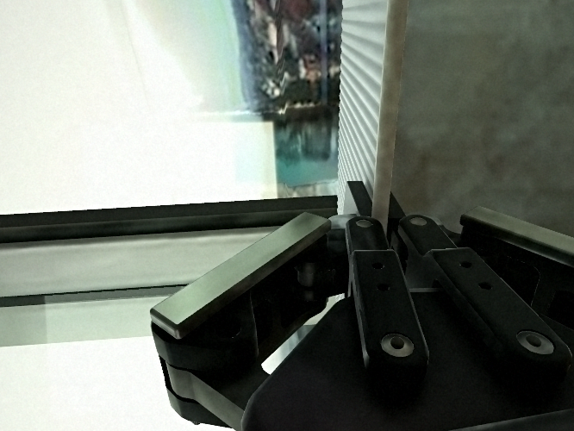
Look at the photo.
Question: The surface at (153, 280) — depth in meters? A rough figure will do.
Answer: 0.86

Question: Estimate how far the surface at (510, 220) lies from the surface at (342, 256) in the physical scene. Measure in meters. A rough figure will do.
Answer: 0.05

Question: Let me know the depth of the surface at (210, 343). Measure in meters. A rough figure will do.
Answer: 0.08

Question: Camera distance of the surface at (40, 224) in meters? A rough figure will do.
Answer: 0.78

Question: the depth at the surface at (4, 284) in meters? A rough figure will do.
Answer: 0.83

